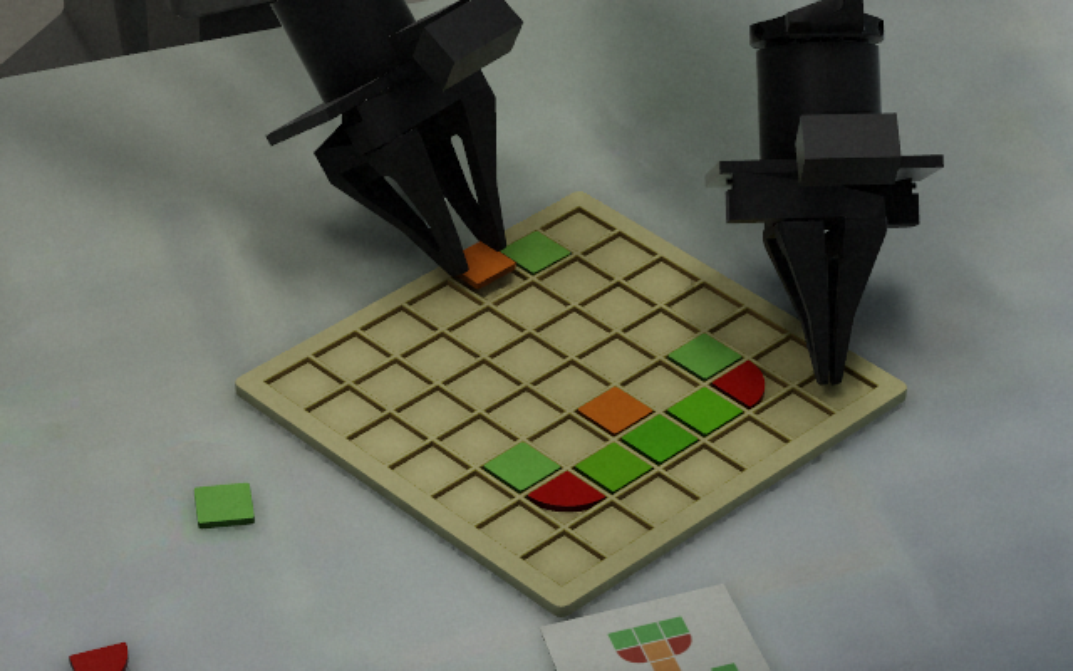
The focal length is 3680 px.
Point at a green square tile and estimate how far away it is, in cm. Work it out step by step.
Pixel: (237, 495)
Opposite edges: (196, 508), (252, 503)
Span in pixels = sqrt((252 - 196)^2 + (508 - 503)^2) = 56 px
Physical span: about 2.5 cm
Depth = focal length * physical span / span in pixels = 3680 * 2.5 / 56 = 164.3 cm
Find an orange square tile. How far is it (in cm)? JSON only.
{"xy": [487, 269], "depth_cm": 175.1}
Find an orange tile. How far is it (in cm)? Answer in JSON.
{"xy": [607, 408], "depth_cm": 167.6}
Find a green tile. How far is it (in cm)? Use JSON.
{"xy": [622, 463], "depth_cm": 164.5}
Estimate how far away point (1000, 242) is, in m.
1.79
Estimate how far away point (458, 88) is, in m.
1.73
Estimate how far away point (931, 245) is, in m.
1.79
